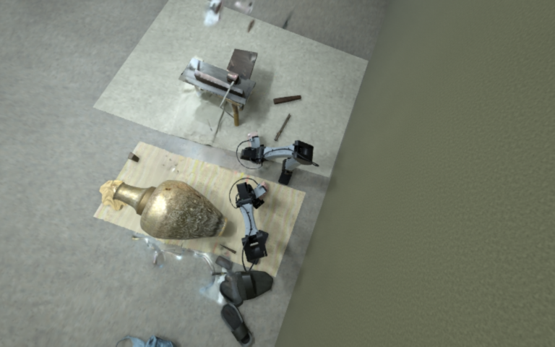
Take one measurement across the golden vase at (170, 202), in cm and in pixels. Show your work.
Actual size ≈ 30.5 cm
Edge pixels: (170, 180), (170, 239)
Apparent size = 239 - 180 = 59 px
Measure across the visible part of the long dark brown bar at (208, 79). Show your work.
Actual size ≈ 21.5 cm
Edge pixels: (194, 74), (228, 88)
Apparent size = sqrt((228 - 194)^2 + (88 - 74)^2) = 37 px
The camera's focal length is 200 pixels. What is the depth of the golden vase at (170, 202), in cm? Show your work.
Depth = focal length * actual size / apparent size = 200 * 30.5 / 59 = 103.4 cm
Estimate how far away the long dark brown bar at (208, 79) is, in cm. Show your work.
Depth = focal length * actual size / apparent size = 200 * 21.5 / 37 = 116.2 cm
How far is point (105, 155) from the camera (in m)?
1.331
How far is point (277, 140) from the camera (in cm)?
146.0
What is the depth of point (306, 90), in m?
1.574
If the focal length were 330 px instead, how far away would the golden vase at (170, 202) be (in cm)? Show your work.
Depth = focal length * actual size / apparent size = 330 * 30.5 / 59 = 170.6 cm
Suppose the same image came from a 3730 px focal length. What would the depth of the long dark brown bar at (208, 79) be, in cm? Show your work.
Depth = focal length * actual size / apparent size = 3730 * 21.5 / 37 = 2167.4 cm
